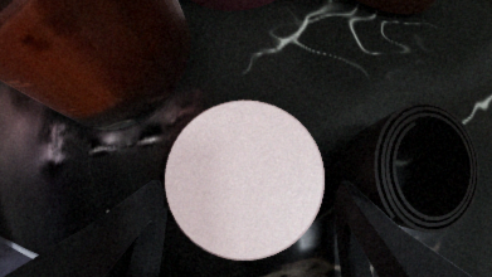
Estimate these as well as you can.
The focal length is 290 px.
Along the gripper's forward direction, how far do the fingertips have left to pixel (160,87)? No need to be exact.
3 centimeters or so.

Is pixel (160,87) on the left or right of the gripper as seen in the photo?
Left, no doubt.

